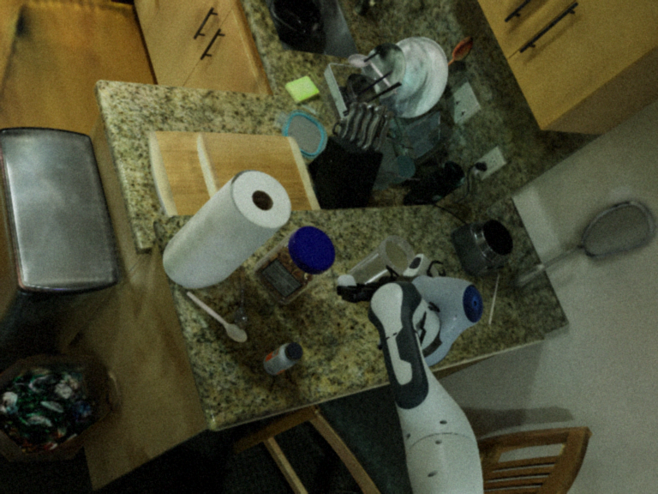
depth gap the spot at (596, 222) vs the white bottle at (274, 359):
1.6ft
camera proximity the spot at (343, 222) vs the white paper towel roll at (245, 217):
The white paper towel roll at (245, 217)
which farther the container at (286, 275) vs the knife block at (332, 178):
The knife block
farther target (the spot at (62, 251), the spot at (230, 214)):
The spot at (62, 251)
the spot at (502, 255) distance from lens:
6.6ft
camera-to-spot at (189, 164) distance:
5.8ft
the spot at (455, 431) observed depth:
3.2ft
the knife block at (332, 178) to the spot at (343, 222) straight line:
0.5ft
